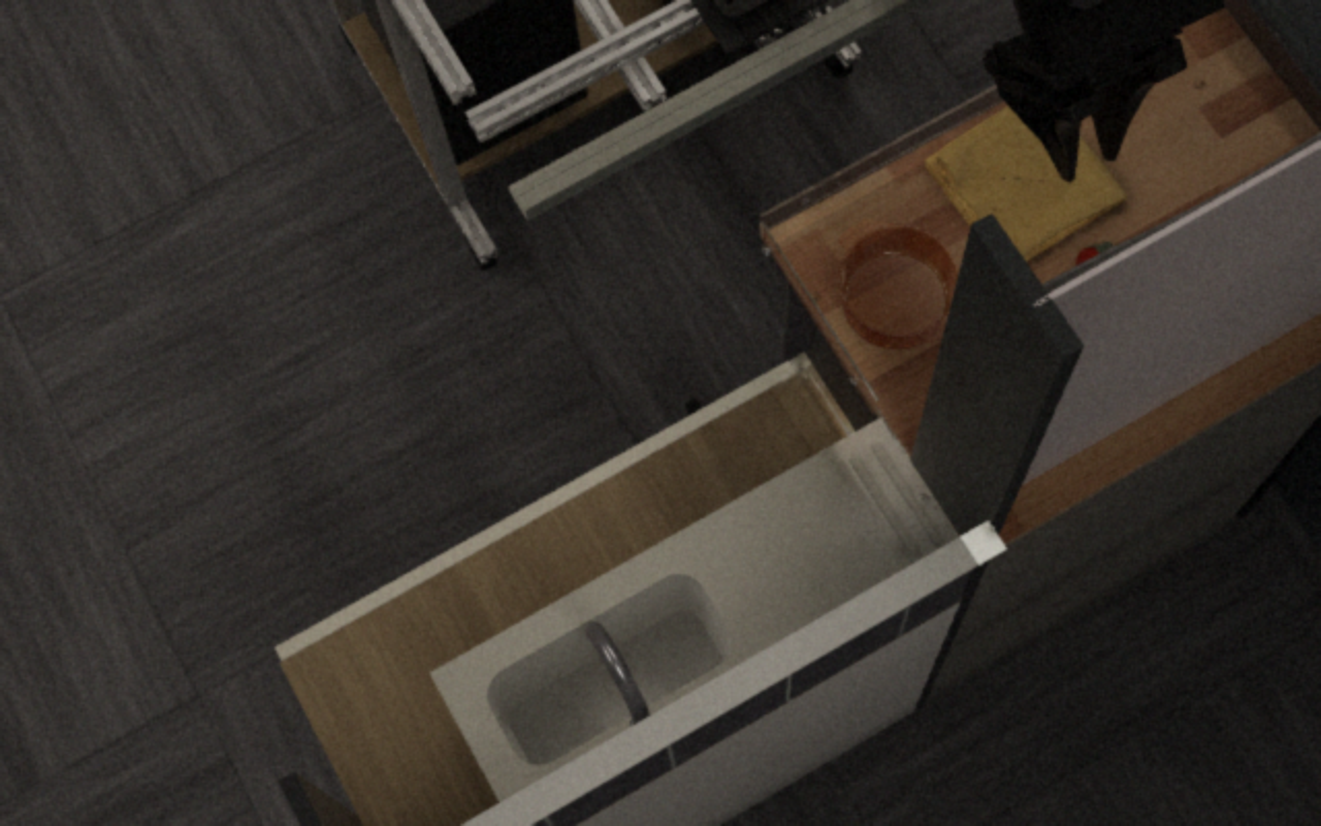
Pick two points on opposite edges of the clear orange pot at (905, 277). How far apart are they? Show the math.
Real span ≈ 9.0 cm
Edges: (898, 225), (898, 348)
Apparent span = 348 - 225 = 123 px
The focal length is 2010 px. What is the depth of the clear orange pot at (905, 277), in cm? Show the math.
Distance = focal length × real span / apparent span = 2010 × 9.0 / 123 = 147.1 cm
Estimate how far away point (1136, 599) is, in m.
2.001
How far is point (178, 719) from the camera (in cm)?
200.4
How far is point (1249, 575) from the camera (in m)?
2.004
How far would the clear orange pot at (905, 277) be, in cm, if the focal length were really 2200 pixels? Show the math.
Distance = focal length × real span / apparent span = 2200 × 9.0 / 123 = 161.0 cm
